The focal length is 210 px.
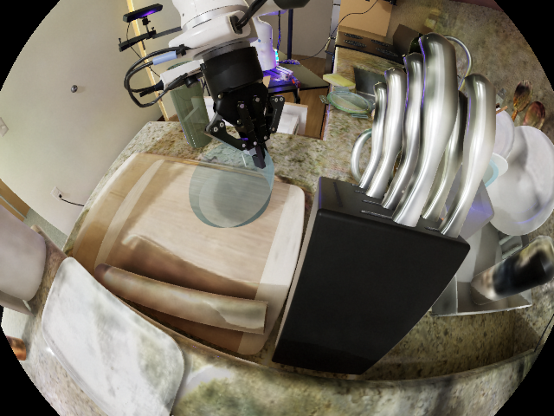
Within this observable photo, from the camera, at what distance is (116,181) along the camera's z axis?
400 millimetres

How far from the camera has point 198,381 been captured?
142 mm

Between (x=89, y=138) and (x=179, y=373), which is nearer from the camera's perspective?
(x=179, y=373)

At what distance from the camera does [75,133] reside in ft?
3.11

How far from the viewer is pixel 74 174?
1031mm

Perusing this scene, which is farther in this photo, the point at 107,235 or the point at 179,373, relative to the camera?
the point at 107,235

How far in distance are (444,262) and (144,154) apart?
1.953 feet

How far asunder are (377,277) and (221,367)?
0.16 meters

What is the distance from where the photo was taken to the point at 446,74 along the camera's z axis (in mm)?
77

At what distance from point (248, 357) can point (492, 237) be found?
598 millimetres

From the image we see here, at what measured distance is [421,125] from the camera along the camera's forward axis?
0.10 m

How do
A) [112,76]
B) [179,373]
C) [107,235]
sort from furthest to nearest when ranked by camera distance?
1. [112,76]
2. [107,235]
3. [179,373]

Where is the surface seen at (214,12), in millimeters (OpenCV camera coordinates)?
(-66, -206, 142)

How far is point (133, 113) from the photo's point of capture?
148.5 centimetres

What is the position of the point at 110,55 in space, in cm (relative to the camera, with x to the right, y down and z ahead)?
(-134.6, -123.4, 94.7)

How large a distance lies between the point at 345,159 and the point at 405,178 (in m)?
0.33

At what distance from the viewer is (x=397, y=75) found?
0.13m
